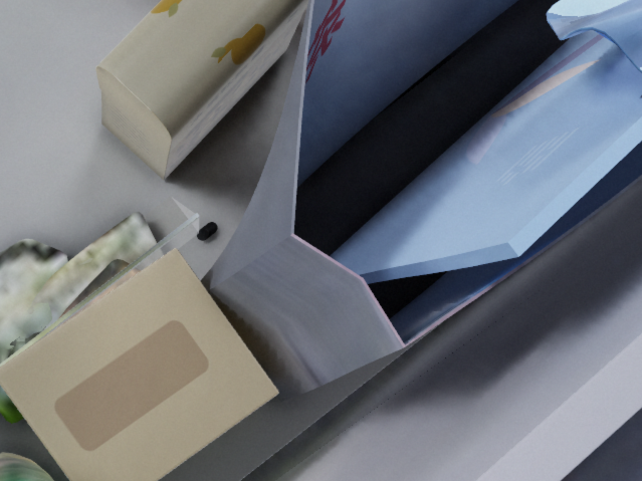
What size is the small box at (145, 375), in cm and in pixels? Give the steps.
Real size ≈ 9.2 cm
Opposite edges: (45, 447), (227, 318)
Apparent size = √((227 − 45)² + (447 − 318)²) = 223 px
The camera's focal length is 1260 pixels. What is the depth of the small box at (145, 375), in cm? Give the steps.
Distance = focal length × real size ÷ apparent size = 1260 × 9.2 ÷ 223 = 52.0 cm
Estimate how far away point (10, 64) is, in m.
0.631
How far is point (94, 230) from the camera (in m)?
0.631
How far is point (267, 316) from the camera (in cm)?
53.3
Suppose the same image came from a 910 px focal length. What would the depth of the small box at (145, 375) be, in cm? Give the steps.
Distance = focal length × real size ÷ apparent size = 910 × 9.2 ÷ 223 = 37.5 cm
